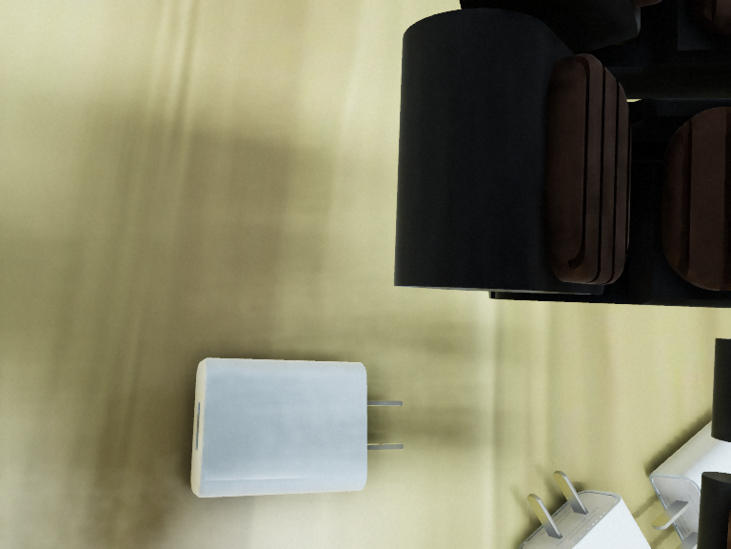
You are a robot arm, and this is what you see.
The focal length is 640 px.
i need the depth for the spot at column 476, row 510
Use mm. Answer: 213
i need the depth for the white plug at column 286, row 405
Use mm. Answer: 175
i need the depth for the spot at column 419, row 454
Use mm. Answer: 210
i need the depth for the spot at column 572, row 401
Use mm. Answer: 236
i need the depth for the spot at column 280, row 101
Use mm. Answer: 219
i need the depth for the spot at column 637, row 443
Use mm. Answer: 242
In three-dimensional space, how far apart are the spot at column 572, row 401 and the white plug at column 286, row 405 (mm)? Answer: 116
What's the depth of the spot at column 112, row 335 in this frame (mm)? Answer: 184
